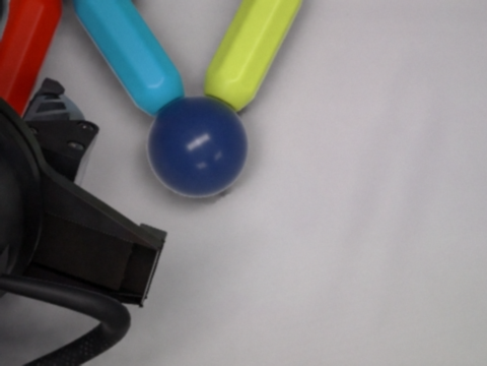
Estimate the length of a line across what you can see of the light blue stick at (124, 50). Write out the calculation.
True span ≈ 1.8 cm
Endpoints: (107, 62), (152, 32)
Span in pixels = √((152 - 107)² + (62 - 32)²) = 54 px
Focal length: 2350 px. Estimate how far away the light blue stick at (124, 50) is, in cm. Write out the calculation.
Depth = focal length · true span / span in pixels = 2350 · 1.8 / 54 = 78.3 cm
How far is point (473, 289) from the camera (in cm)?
81.6
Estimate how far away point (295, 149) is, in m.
0.823
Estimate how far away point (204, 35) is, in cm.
82.9
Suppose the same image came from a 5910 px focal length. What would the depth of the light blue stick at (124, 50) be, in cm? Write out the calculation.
Depth = focal length · true span / span in pixels = 5910 · 1.8 / 54 = 197.0 cm
